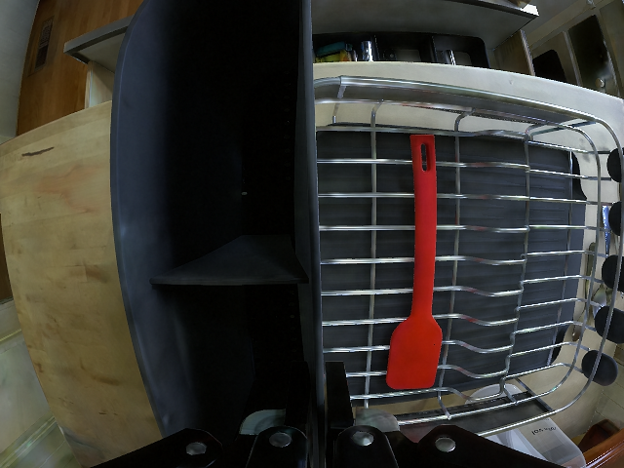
The dish drying rack located at 379,92 appears at a camera distance of 23.2 cm.
The depth at the red spatula located at 420,351 is 28.6 cm.
The range from the camera to the spot at pixel 461,139 is 29.9 cm.
